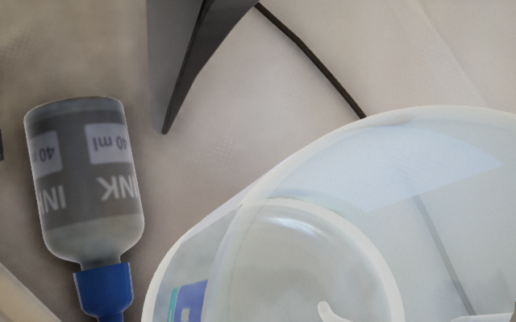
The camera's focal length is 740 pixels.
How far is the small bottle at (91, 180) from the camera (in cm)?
25.4
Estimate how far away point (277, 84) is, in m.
0.318
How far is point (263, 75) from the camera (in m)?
0.317
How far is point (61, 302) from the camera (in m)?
0.279
